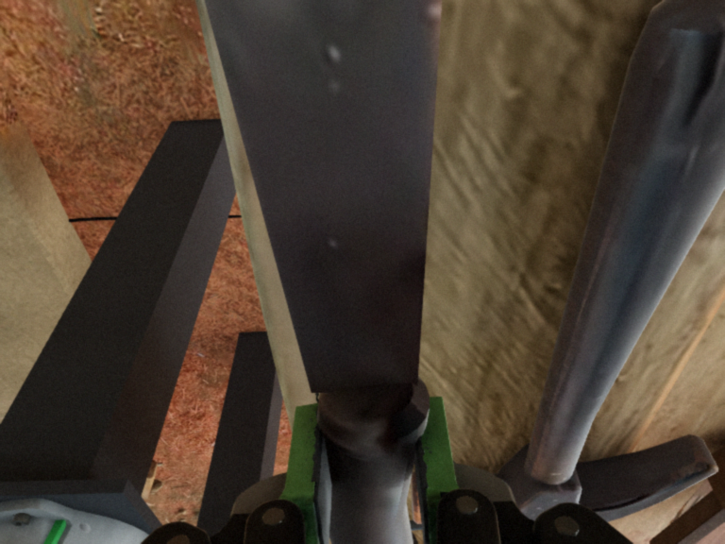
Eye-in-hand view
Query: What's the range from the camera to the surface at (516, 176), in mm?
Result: about 167 millimetres
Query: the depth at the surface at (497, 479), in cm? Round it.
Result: about 12 centimetres
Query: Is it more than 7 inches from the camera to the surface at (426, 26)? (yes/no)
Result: no
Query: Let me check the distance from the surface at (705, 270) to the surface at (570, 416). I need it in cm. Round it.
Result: about 7 centimetres
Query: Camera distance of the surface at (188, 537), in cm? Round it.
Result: about 10 centimetres
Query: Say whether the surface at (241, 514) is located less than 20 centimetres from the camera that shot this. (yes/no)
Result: yes
